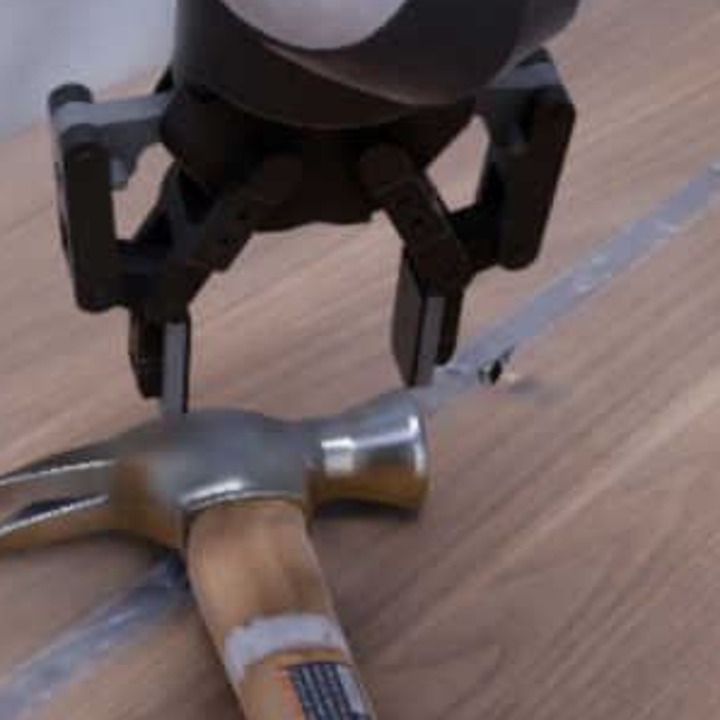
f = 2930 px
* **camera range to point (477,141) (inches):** 48.2
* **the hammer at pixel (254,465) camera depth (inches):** 36.8
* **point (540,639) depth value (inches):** 35.6
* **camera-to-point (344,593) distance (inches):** 36.5
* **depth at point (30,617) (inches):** 35.9
